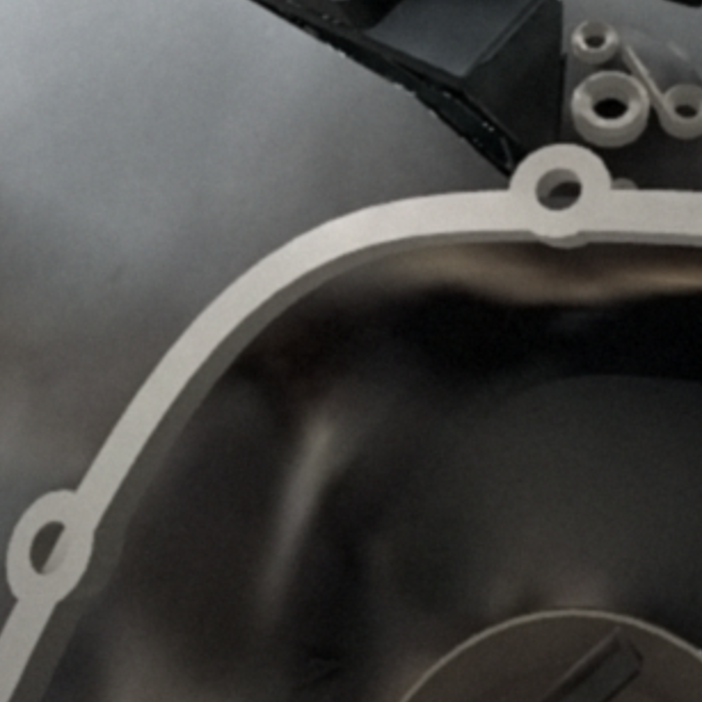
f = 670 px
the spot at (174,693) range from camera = 0.144 meters
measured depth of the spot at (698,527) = 0.145 meters
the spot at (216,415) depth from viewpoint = 0.123 meters
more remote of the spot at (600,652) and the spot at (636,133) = the spot at (636,133)
